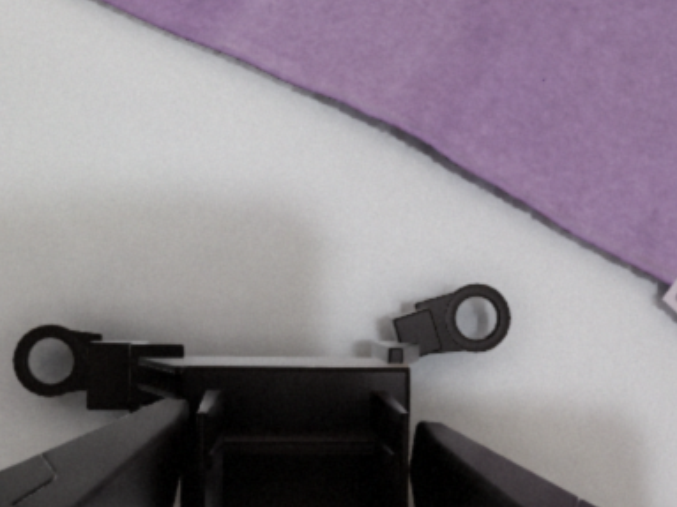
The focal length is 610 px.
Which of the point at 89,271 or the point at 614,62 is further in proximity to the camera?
the point at 614,62

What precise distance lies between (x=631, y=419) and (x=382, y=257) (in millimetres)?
72

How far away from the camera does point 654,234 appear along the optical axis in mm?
162

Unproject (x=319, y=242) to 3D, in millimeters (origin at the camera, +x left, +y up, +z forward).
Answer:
(5, 2, 158)

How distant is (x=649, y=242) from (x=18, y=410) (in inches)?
6.33

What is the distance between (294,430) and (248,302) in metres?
0.051

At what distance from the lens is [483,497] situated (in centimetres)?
7.8

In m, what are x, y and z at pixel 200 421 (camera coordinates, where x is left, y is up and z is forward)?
(0.019, -0.024, 0.083)

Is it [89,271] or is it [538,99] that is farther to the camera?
[538,99]

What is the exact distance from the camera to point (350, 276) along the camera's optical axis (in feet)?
0.508

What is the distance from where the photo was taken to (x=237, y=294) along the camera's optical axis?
0.151m

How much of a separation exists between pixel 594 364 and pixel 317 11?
0.122m

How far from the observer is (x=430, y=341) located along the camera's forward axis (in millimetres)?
136

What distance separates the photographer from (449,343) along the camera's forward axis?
0.140m

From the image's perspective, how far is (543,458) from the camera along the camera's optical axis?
14.2cm

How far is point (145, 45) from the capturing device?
0.576 feet

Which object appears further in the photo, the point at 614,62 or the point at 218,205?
the point at 614,62

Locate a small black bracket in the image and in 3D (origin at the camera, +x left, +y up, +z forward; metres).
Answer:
(345,430), at (-0.001, -0.032, 0.106)
